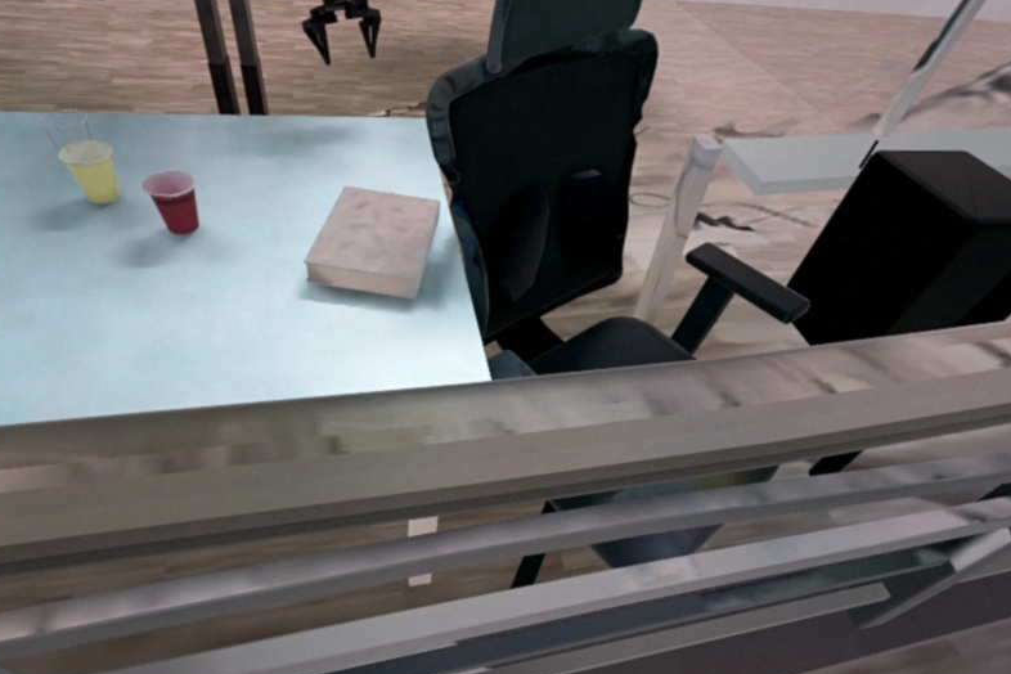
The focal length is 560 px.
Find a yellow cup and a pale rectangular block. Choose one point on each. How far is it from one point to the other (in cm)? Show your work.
Yellow cup: at (79, 158), depth ≈ 92.2 cm
Pale rectangular block: at (378, 254), depth ≈ 86.2 cm
Gap in the image plane ≈ 52.9 cm
Depth gap = 92.2 - 86.2 = 6.0 cm
Total distance = √(gap in the image plane² + depth gap²) = √(52.9² + 6.0²) = 53.2 cm
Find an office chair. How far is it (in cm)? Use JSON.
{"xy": [560, 233], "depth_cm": 114.1}
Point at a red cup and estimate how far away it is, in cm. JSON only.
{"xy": [176, 183], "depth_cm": 89.7}
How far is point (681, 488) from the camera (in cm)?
102.2
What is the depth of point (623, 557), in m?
0.941
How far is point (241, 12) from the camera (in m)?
1.653
